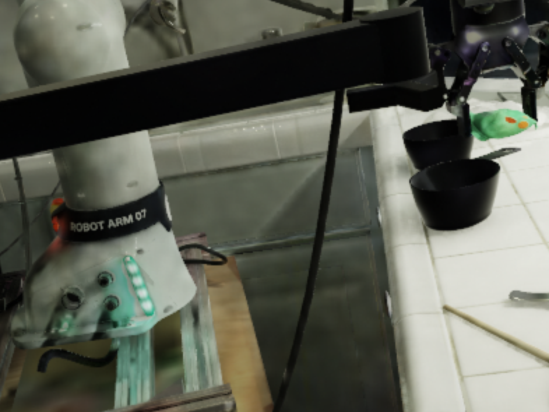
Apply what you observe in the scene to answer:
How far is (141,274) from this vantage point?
3.493ft

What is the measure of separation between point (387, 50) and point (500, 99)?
3.596 feet

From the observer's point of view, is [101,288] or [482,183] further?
[101,288]

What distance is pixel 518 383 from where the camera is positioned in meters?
0.660

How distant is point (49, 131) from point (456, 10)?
0.694m

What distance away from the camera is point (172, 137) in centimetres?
154.4

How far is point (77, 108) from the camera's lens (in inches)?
13.93

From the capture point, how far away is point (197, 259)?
127.8 centimetres

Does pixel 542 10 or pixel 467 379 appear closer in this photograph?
pixel 467 379

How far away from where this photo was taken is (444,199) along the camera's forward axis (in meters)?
0.924

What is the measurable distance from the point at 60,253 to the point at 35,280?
4.3 cm

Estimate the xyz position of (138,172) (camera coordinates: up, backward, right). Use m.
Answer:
(0.038, -1.060, -0.152)

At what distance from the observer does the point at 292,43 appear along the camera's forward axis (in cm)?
34.9

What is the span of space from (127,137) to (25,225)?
24.3 cm

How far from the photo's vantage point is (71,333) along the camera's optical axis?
1.072 meters

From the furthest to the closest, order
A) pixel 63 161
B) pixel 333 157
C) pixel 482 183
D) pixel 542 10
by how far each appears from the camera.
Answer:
pixel 542 10 > pixel 63 161 > pixel 482 183 > pixel 333 157

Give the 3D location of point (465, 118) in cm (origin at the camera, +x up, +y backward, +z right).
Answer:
(9.3, -100.5, 20.3)
